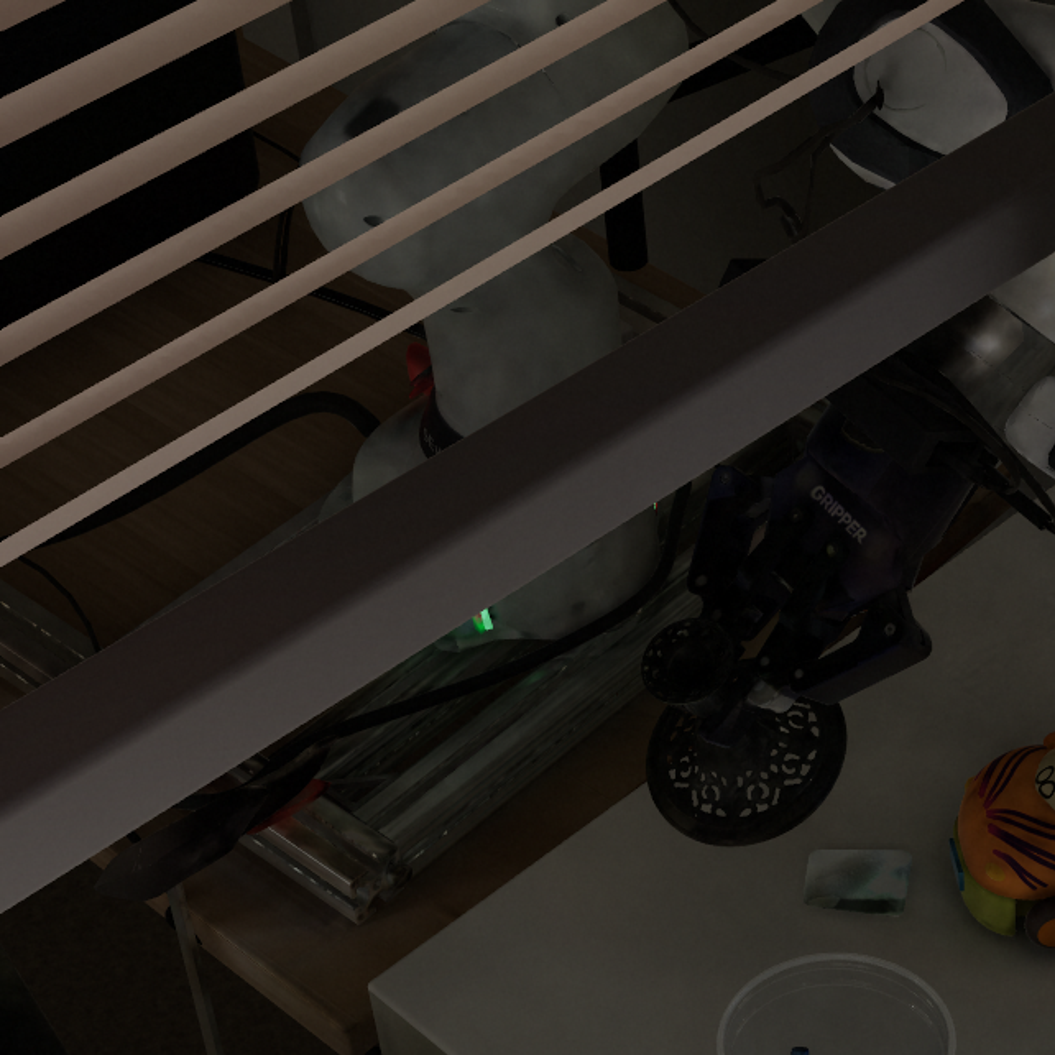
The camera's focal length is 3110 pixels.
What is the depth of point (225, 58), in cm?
217.2
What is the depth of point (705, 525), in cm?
137.5
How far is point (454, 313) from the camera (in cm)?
169.8
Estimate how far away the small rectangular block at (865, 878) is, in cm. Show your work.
Physical size ~ 4.9 cm
Edges: (807, 872), (908, 884)
Size in the image = sqrt((908 - 807)**2 + (884 - 872)**2) = 102 px
Distance from the camera = focal length * physical size / size in the image = 3110 * 4.9 / 102 = 149.4 cm
